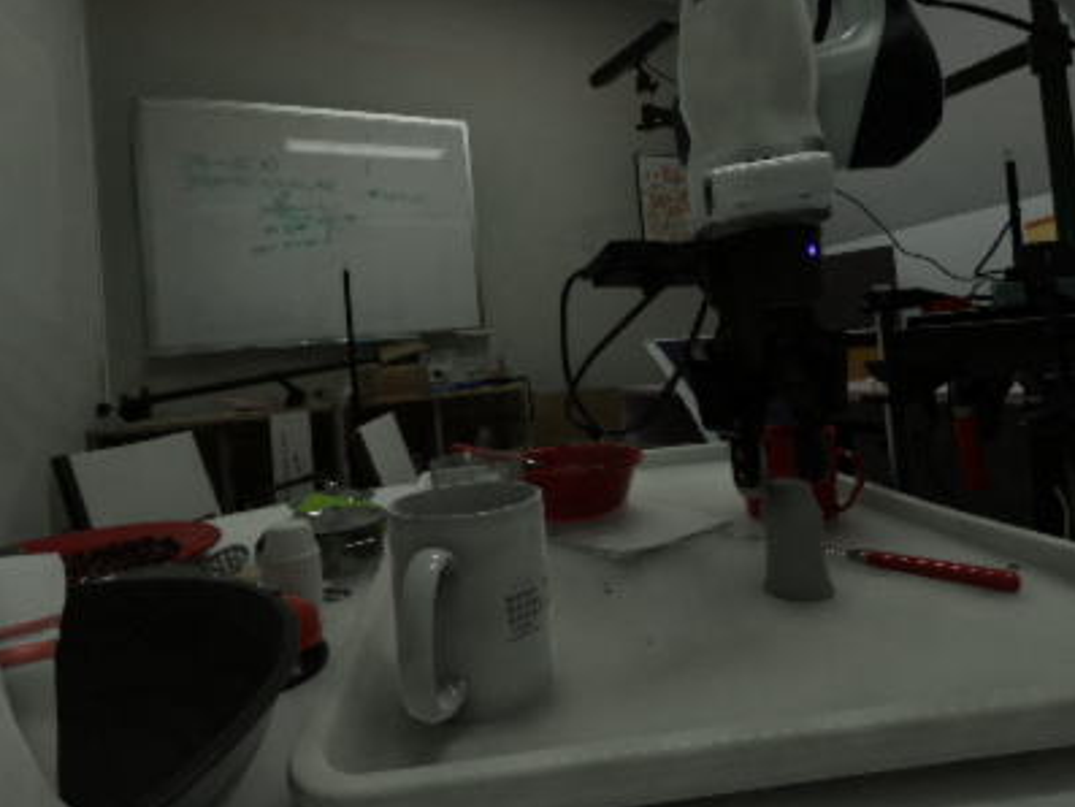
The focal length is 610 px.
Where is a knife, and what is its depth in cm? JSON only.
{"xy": [905, 564], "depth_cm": 41.3}
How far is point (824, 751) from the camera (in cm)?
22.9
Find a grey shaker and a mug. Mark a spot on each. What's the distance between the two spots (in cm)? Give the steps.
Grey shaker: at (794, 548), depth ~ 39.0 cm
Mug: at (467, 591), depth ~ 28.2 cm
Offset in the image plane ~ 20.0 cm
Depth offset = 39.0 - 28.2 = 10.8 cm
Total distance = sqrt(offset in the image plane**2 + depth offset**2) = sqrt(20.0**2 + 10.8**2) = 22.7 cm
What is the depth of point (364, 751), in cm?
26.9
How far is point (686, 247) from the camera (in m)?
0.44
